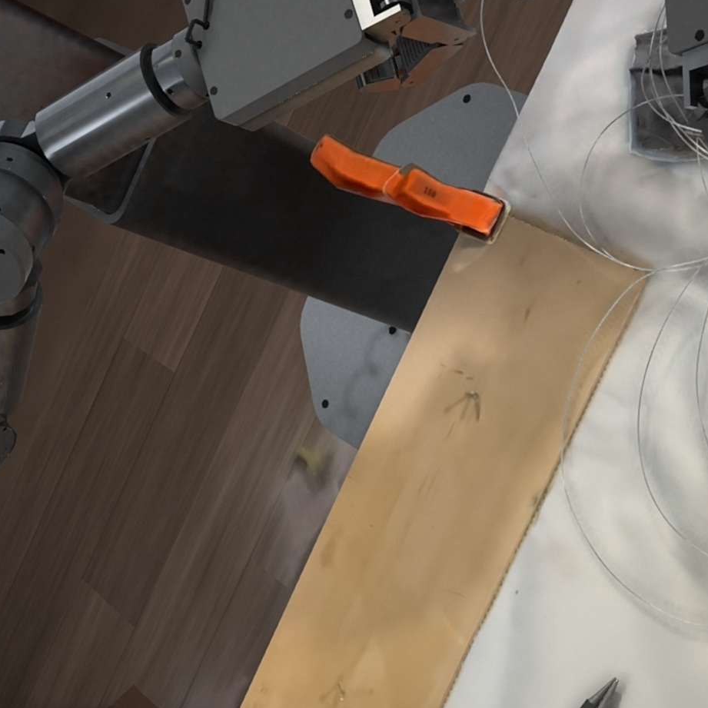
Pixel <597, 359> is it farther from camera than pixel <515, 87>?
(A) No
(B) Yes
A
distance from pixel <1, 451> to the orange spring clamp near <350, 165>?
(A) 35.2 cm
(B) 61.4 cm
A
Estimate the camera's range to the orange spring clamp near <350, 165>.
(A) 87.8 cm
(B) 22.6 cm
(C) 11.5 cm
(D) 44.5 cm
A
